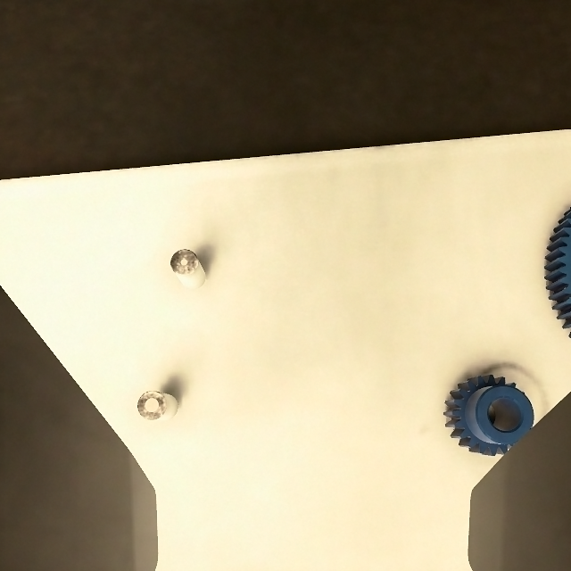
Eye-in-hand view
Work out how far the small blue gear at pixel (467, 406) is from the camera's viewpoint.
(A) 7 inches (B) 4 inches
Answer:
A
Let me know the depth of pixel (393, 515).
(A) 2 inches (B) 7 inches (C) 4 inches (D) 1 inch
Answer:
B
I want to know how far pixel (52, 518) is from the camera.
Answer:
2 inches
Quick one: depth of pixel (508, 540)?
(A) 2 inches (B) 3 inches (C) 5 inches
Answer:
B
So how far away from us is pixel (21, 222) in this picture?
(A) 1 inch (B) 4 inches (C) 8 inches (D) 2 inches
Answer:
C
